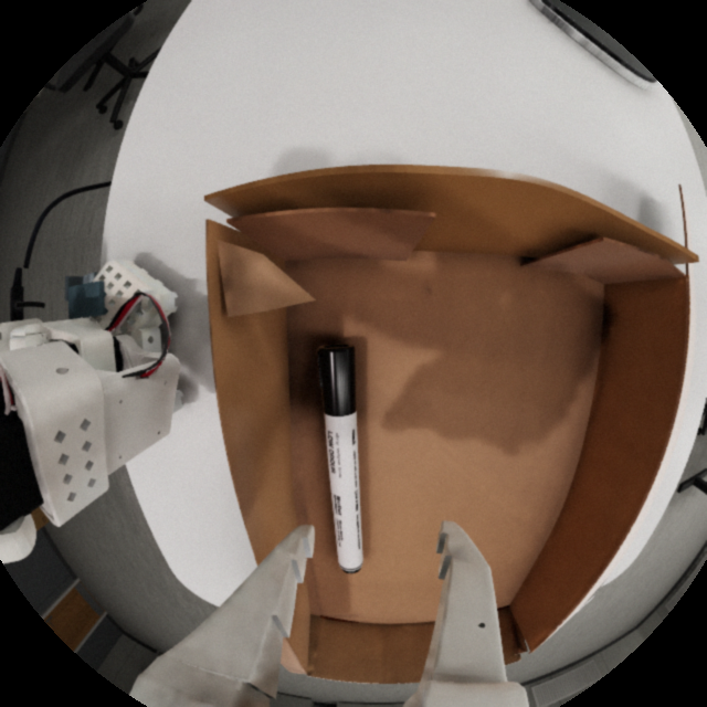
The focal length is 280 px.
[INFO] sensor-to-white pen @ (349,531) distance: 13.3 cm
[INFO] more distant of the spot at pixel (580,245) / the spot at pixel (105,278): The spot at pixel (105,278)
[INFO] dist the white pen @ (349,531) to the spot at pixel (288,544): 7.9 cm
[INFO] the spot at pixel (618,403) distance from lens: 10.6 cm
[INFO] shallower of the spot at pixel (373,340) and the spot at pixel (288,544): The spot at pixel (288,544)
[INFO] depth at the spot at pixel (438,351): 13.0 cm
[INFO] the spot at pixel (613,407) distance from viewpoint: 10.9 cm
[INFO] the spot at pixel (373,340) → the spot at pixel (613,407) length: 14.4 cm
